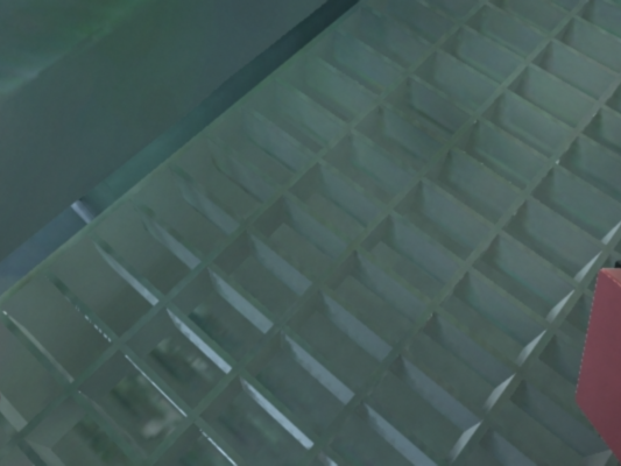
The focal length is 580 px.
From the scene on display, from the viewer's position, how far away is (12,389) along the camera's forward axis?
0.37 metres

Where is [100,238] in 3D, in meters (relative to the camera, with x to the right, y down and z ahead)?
(-0.121, 0.003, 0.331)

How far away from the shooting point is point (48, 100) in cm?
27.3

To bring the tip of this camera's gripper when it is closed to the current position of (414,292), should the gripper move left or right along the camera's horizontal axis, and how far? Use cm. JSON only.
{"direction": "right", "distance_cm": 6.1}

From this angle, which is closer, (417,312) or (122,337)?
(122,337)

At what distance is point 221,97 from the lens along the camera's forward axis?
1.230 feet

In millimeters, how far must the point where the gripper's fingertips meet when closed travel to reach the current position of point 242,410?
345

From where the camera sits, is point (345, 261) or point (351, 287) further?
point (351, 287)

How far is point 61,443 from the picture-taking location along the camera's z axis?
39.8cm

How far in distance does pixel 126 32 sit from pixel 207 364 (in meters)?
0.24

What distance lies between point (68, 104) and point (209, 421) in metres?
0.18

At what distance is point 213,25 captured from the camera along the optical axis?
335 mm

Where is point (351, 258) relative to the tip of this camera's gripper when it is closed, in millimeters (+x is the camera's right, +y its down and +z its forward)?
(28, -1, 250)

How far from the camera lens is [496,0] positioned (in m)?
0.45

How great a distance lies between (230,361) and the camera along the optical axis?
0.984 ft

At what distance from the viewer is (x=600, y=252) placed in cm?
33.9

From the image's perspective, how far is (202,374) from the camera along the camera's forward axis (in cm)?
42.3

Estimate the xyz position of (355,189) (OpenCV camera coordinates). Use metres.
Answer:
(0.028, -0.027, 0.352)

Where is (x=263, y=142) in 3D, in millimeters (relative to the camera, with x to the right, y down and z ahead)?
(-32, -62, 394)

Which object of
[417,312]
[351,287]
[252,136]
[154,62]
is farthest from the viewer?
[351,287]

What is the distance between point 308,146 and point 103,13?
0.26 meters

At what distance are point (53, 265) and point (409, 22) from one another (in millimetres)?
315

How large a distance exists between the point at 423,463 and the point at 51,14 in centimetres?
27.7

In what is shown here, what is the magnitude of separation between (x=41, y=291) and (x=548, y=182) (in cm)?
32.0

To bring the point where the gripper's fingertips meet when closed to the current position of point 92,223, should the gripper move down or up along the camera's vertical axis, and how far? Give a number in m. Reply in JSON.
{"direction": "up", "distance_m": 0.022}

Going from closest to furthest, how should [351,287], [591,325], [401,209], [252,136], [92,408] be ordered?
[591,325] < [92,408] < [401,209] < [252,136] < [351,287]

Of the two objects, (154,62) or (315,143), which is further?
(315,143)
